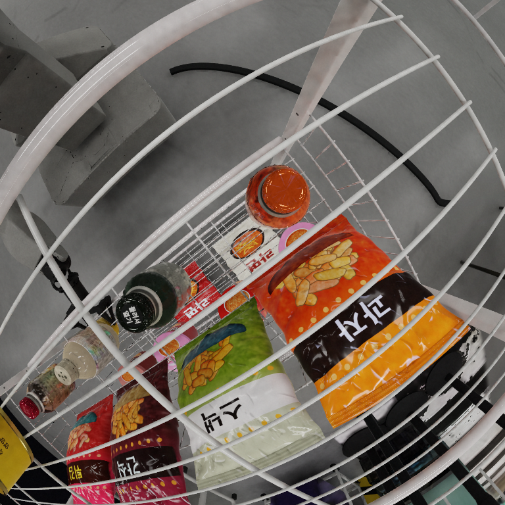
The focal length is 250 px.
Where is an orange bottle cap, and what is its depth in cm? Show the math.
Location: (275, 193)
Edges: (268, 207), (300, 175)
Apparent span = √((300 − 268)² + (207 − 175)²) = 45 px
Actual span ≈ 3.8 cm
Depth = focal length × actual span ÷ apparent span = 250 × 3.8 ÷ 45 = 21.1 cm
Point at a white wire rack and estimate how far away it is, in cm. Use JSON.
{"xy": [114, 68], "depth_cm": 5.2}
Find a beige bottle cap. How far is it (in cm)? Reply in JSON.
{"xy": [63, 373], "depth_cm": 21.5}
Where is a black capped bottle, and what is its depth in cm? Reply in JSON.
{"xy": [156, 281], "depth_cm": 24.1}
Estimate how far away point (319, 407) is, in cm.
100.3
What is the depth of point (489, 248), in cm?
94.2
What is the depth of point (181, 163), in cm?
88.6
